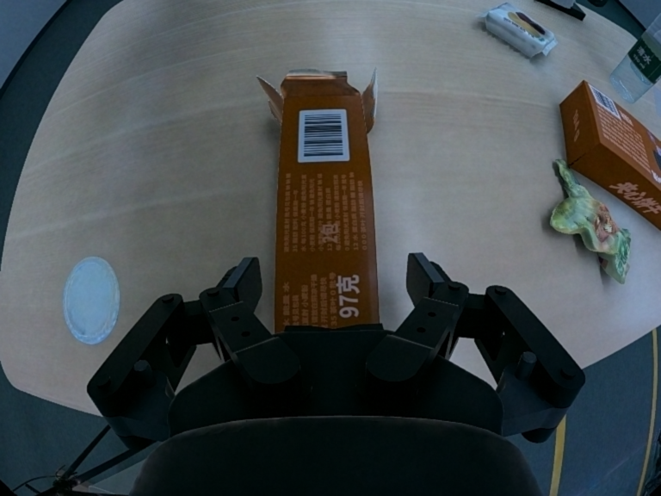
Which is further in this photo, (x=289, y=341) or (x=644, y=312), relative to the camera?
(x=644, y=312)

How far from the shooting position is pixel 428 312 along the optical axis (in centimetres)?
8.3

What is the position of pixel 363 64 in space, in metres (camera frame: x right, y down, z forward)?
(0.032, -0.177, 0.244)

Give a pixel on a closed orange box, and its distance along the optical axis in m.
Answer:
(607, 152), 0.169 m

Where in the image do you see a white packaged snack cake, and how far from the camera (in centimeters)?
[526,37], 23.5 centimeters

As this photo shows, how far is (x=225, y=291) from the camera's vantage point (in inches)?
4.31

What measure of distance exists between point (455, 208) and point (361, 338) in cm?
15.7

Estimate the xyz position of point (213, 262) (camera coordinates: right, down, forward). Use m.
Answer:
(-0.081, 0.010, 0.194)

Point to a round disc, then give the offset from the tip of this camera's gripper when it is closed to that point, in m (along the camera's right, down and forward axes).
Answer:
[83,300], offset (-0.211, 0.033, 0.029)

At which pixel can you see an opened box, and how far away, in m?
[313,257], 0.140 m

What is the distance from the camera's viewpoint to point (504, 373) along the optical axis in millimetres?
70

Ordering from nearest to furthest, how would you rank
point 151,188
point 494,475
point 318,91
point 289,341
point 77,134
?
point 494,475
point 289,341
point 318,91
point 151,188
point 77,134

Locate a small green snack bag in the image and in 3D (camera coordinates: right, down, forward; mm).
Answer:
(584, 221), at (211, -22, 179)

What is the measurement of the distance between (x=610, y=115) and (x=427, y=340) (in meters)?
0.316

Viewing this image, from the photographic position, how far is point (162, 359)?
0.082 m

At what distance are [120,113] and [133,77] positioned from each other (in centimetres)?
6.1

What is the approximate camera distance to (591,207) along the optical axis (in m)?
0.177

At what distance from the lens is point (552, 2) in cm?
30.6

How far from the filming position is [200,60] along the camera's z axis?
0.831 feet

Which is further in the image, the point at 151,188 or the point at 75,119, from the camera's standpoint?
the point at 75,119

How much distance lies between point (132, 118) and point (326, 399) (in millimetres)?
317

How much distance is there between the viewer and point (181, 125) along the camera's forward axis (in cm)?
22.8
